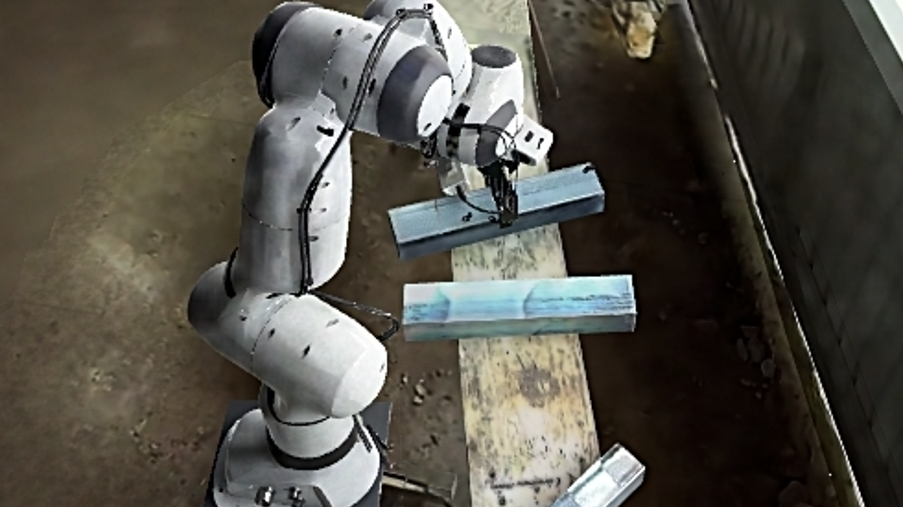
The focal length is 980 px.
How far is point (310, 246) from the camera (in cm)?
100.2
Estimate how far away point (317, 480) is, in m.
1.268
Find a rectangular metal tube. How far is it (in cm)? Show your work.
Location: (492, 306)
Edges: (403, 312), (633, 302)
Apparent size = √((633 - 403)² + (312 - 302)²) = 230 px
Physical size ≈ 35.6 cm
Distance = focal length · physical size / apparent size = 980 · 35.6 / 230 = 151.7 cm
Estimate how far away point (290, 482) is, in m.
1.272
